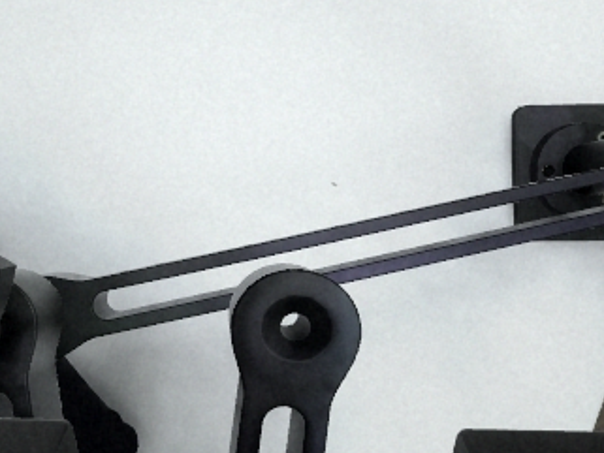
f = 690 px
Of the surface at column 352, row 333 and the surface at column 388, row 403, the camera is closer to the surface at column 352, row 333.
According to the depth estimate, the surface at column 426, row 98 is 39.2 centimeters from the camera.
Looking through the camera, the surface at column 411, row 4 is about 39.2 centimeters away.
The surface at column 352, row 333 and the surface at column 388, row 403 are 26.3 centimeters apart.
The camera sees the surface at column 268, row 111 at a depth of 38.2 centimeters.
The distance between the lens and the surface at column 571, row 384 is 40.1 centimeters.
